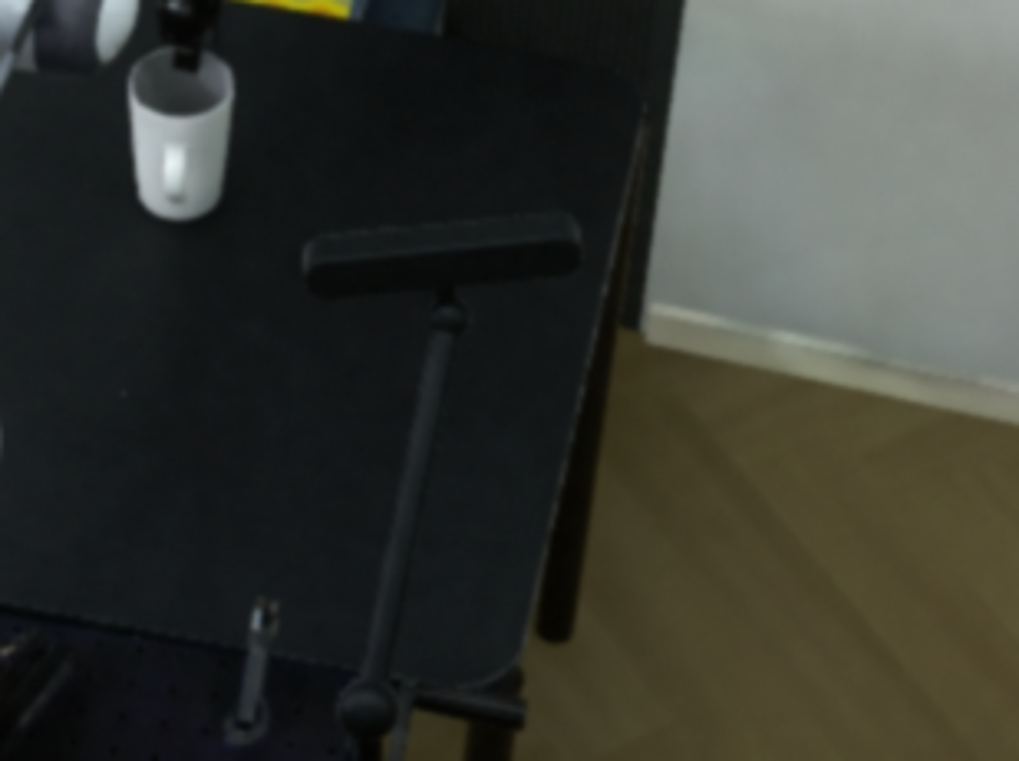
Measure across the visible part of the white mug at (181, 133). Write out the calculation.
Real size ≈ 7.6 cm
Edges: (132, 133), (226, 133)
Apparent size = 226 - 132 = 94 px
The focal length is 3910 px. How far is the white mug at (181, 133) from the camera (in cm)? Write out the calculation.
Depth = focal length × real size / apparent size = 3910 × 7.6 / 94 = 316.1 cm
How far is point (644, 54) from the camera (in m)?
3.908
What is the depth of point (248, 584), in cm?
296.4
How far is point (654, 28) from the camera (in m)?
3.881
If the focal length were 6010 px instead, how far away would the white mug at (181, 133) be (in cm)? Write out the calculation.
Depth = focal length × real size / apparent size = 6010 × 7.6 / 94 = 485.9 cm
